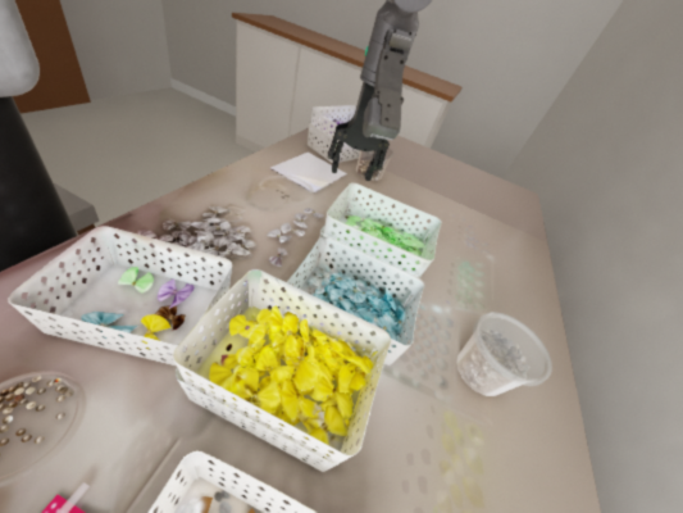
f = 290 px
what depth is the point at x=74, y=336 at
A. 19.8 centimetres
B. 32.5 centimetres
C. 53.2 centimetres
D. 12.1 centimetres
B.
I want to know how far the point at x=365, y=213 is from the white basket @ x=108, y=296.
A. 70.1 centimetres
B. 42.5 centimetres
B.
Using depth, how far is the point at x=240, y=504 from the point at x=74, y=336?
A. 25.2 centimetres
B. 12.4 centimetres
A.
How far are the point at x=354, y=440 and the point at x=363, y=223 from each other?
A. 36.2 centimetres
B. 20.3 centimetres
A.
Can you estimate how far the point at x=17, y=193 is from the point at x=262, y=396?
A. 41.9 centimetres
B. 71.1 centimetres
A.
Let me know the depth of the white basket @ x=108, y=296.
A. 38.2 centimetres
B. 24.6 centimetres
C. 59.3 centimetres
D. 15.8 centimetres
A.
